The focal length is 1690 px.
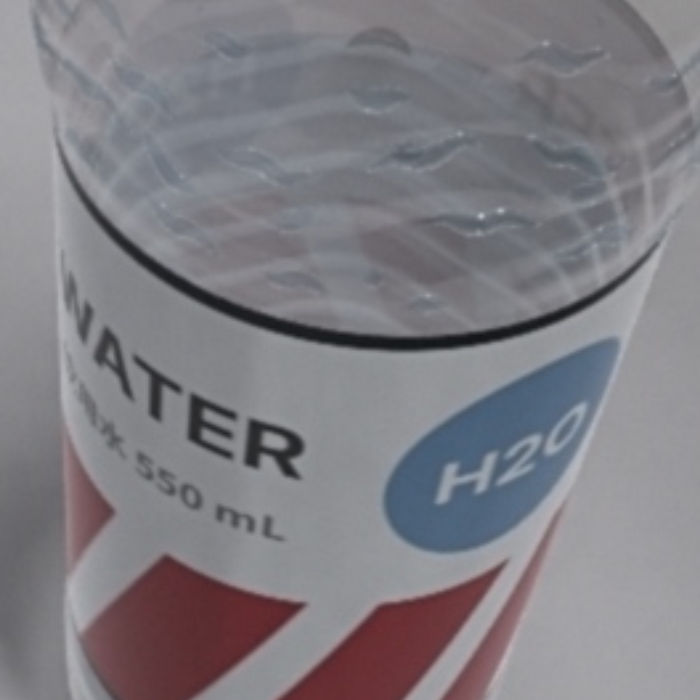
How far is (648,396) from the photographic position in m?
0.317

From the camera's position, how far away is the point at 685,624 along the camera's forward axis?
285 mm

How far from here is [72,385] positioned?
184mm

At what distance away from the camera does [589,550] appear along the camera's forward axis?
293mm

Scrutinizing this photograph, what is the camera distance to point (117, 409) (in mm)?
173

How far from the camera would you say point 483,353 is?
0.153 meters

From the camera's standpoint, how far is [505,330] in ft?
0.496

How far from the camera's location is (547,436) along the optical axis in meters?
0.171
